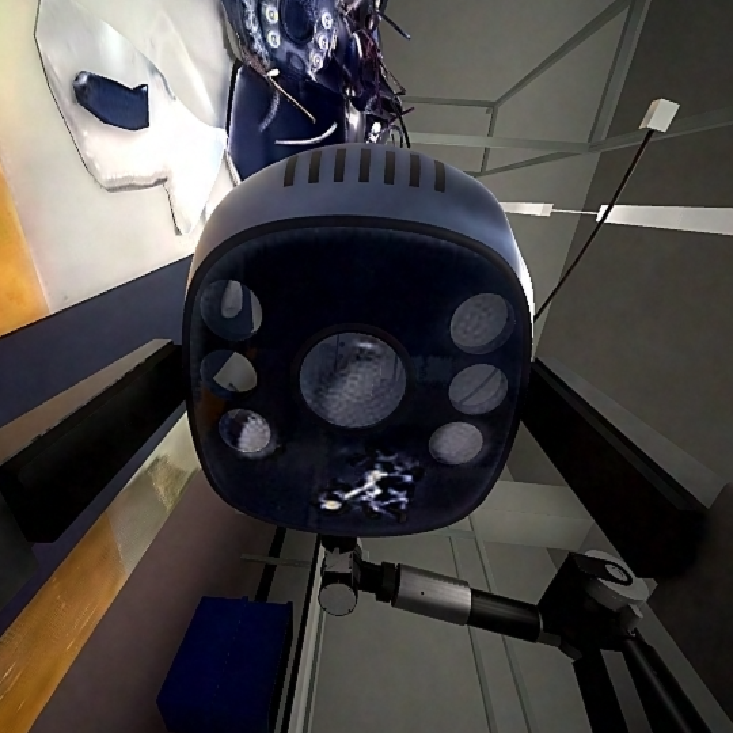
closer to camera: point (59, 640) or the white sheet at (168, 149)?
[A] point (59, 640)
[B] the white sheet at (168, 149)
[A]
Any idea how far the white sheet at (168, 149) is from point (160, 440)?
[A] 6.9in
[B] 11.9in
[A]
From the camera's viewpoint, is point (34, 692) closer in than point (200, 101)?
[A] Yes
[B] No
[A]
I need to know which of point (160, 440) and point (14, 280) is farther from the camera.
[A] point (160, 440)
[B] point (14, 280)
[A]
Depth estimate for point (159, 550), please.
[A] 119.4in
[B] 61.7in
[B]
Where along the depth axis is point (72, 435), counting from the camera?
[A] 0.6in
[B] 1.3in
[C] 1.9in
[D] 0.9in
[C]
